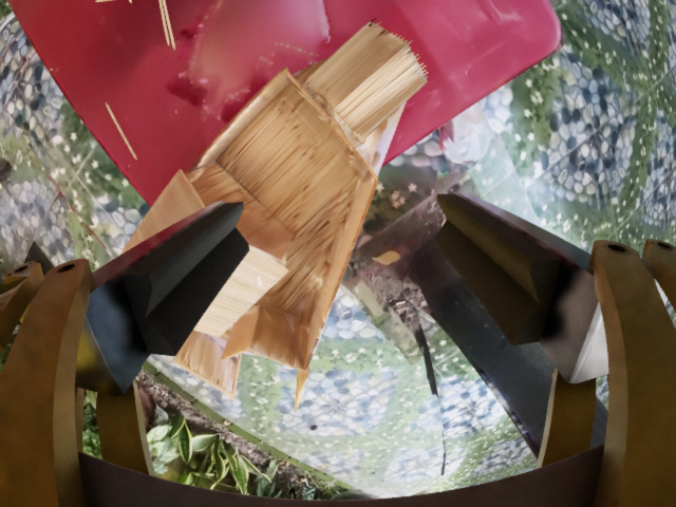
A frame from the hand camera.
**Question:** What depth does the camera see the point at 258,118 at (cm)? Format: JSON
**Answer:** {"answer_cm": 22.1}

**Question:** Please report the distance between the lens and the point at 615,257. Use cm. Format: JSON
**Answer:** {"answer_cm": 3.8}

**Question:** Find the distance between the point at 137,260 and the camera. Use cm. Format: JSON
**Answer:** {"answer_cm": 6.1}

